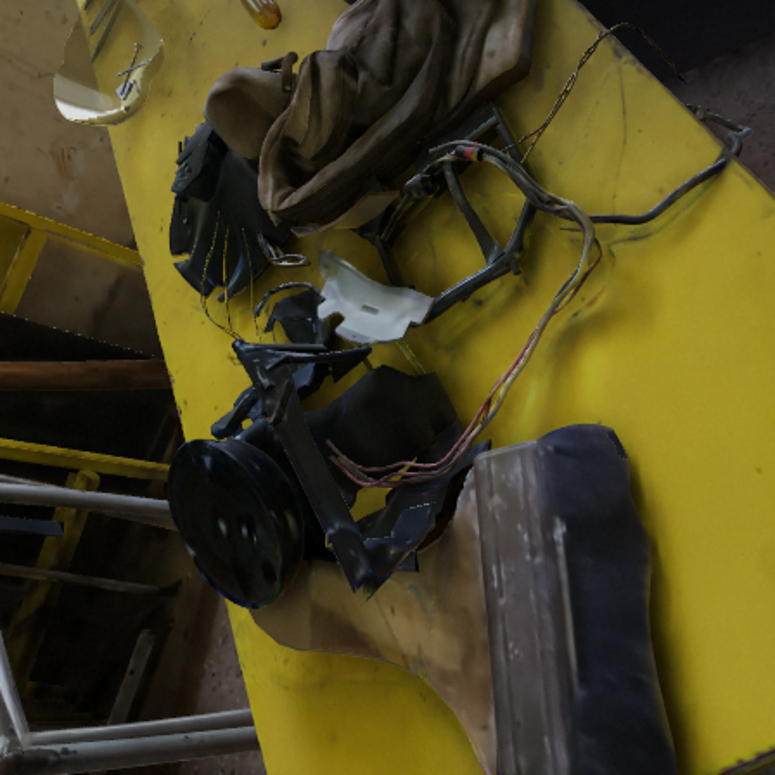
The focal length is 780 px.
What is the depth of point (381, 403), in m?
0.345
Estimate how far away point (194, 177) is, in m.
0.451
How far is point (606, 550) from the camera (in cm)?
27.6
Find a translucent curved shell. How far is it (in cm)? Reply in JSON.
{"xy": [89, 57], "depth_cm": 67.2}
